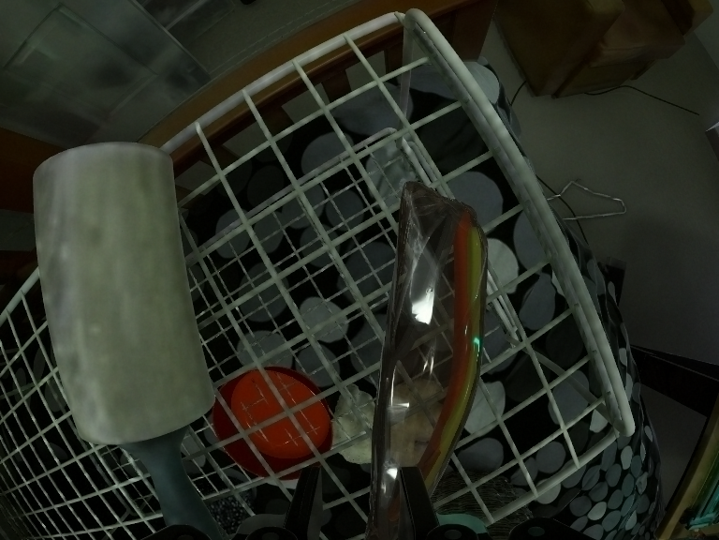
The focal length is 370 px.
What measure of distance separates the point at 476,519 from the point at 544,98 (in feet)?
4.96

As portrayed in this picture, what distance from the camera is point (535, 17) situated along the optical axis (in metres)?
0.88

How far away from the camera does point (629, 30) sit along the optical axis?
748 mm

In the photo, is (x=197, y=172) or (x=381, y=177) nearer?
(x=381, y=177)

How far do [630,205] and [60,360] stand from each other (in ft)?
5.30

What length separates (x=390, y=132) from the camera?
32.9cm

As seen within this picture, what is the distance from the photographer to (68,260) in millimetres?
93

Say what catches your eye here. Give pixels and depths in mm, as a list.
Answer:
- wire shelf (591, 322): 130 mm
- lint roller (115, 241): 100 mm
- white wire rack (404, 155): 330 mm
- eyewear (427, 355): 108 mm

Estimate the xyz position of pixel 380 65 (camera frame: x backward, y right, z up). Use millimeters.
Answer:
(-1278, 82, 794)

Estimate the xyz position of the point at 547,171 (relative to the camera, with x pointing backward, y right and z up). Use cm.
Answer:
(-120.9, 69.5, 36.6)

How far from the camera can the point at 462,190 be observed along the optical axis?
489mm

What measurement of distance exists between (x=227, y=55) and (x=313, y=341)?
1.64 meters

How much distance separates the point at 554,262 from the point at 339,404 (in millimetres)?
374

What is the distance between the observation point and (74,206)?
93mm

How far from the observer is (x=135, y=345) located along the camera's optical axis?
101mm

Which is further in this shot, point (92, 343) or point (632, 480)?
point (632, 480)

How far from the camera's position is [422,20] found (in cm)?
12.8

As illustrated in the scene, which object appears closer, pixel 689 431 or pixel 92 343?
pixel 92 343
